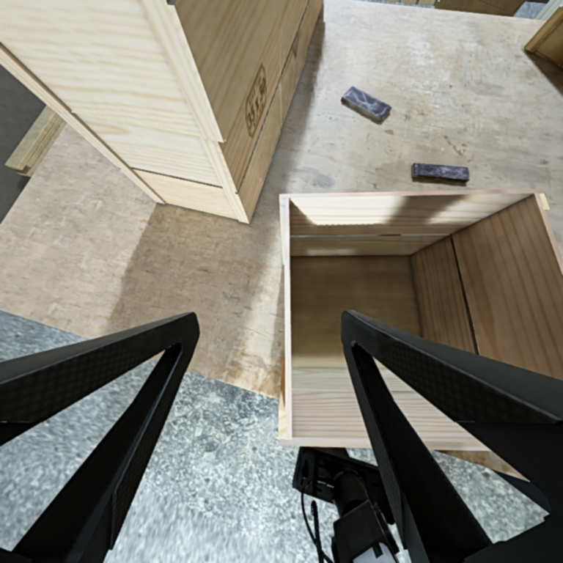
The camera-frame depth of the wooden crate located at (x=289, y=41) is 422mm.
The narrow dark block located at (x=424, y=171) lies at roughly 481mm from the camera.
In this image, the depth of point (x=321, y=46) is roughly 619mm.
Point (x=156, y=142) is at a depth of 295mm.
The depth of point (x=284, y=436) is 171mm.
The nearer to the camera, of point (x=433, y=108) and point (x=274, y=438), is point (x=433, y=108).
